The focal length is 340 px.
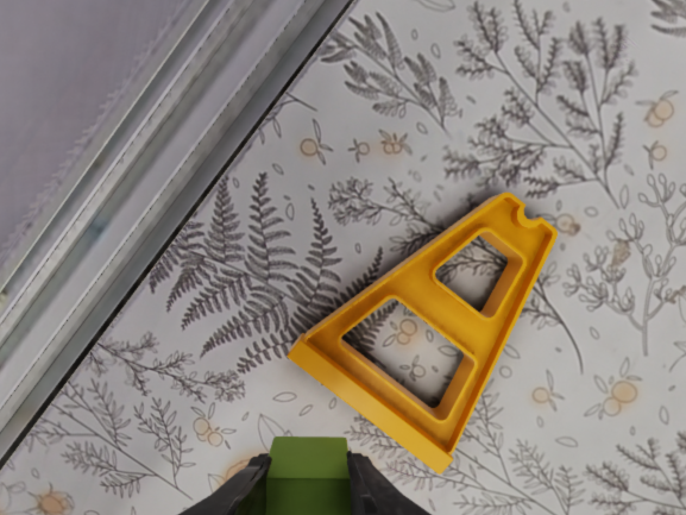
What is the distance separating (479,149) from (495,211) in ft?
0.110

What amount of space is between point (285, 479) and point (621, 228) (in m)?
0.196

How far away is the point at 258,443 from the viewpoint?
0.576 feet

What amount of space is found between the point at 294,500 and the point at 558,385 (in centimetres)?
15.7

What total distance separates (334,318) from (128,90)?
0.654 ft

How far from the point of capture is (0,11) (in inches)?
6.02

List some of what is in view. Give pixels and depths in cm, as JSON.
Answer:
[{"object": "green block", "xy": [320, 484], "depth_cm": 8.9}]

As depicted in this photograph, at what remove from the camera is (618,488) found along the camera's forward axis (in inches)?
7.19

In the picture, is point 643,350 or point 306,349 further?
point 643,350

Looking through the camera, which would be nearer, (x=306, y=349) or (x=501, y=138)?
(x=306, y=349)

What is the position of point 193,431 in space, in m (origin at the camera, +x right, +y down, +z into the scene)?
(-0.084, 0.097, 0.174)

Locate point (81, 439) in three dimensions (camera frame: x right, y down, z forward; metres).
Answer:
(-0.148, 0.103, 0.172)

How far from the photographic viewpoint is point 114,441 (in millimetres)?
173

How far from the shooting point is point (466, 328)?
0.170 m

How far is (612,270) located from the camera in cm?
18.2

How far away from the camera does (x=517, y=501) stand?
18.1cm

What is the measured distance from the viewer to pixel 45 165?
0.726 ft
